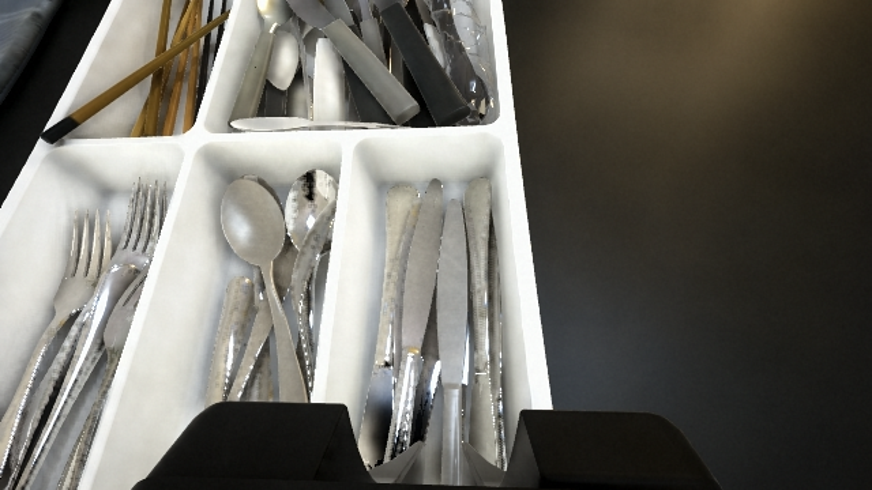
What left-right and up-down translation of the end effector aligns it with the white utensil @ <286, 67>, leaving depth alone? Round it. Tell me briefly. Move 5 inches to the left and 6 inches up.
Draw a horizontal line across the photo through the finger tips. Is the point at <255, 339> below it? No.
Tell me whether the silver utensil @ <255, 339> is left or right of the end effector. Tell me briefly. It's left for the silver utensil @ <255, 339>.
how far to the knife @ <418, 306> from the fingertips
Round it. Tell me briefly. It's 3 inches.
